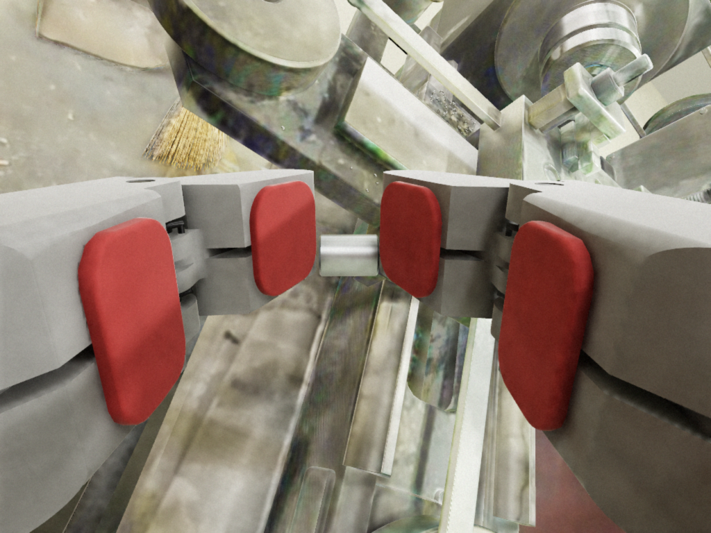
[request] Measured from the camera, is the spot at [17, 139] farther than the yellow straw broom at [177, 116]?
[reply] No.
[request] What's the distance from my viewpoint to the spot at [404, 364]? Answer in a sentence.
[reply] I'd say 22.5cm.
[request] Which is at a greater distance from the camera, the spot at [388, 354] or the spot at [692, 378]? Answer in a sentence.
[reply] My answer is the spot at [388, 354].
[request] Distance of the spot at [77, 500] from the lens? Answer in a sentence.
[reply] It's roughly 74.1cm from the lens.
